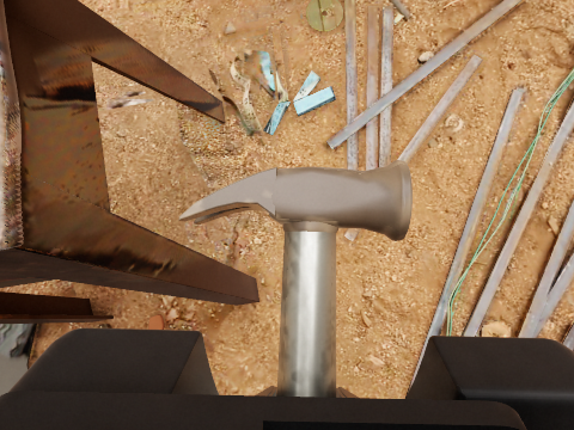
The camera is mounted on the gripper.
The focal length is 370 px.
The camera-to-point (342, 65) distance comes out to sixty-two centimetres.
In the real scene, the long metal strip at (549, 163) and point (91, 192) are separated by sixty-four centimetres, point to point.
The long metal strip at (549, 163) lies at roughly fifty-six centimetres from the camera.
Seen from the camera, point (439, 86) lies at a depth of sixty centimetres.
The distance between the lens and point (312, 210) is thirteen centimetres.
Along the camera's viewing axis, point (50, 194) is twenty centimetres out.
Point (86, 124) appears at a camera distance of twenty-four centimetres.
